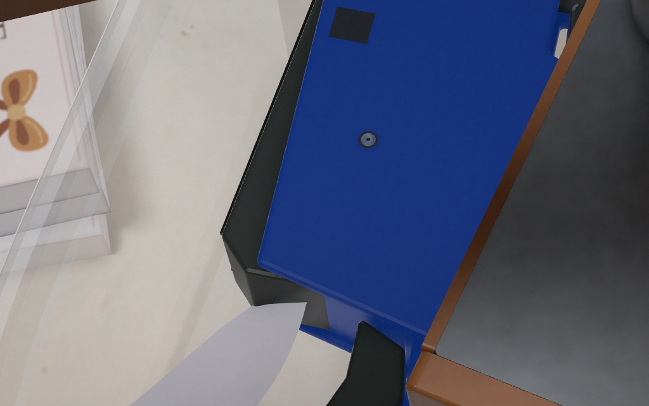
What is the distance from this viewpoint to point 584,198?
23.5 centimetres

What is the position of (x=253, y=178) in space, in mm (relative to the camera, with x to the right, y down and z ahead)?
(-18, -6, 404)

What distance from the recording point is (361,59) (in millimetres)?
412

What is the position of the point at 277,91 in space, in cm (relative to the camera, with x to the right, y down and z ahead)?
(-1.2, -2.9, 41.8)

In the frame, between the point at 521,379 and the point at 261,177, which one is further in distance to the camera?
the point at 261,177

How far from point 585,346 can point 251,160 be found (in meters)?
0.193

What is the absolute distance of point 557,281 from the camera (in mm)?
230

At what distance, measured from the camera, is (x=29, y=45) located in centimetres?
53.8

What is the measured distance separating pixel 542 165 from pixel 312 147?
0.168m

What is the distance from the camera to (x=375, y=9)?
0.419m

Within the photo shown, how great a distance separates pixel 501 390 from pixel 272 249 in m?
0.172

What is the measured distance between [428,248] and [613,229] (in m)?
0.157

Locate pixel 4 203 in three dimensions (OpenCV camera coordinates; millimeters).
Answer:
(-107, 0, 532)

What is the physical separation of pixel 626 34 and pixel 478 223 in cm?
14.7

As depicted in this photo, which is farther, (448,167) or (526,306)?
(448,167)

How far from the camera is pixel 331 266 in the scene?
1.274 feet

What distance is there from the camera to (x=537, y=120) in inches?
9.53

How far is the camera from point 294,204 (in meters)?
0.396

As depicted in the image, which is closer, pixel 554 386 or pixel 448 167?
pixel 554 386

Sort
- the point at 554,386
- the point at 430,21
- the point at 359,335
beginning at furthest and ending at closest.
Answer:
the point at 430,21
the point at 359,335
the point at 554,386

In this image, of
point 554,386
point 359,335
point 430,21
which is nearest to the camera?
point 554,386

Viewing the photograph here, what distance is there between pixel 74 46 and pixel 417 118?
203 millimetres

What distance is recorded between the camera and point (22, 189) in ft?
1.720
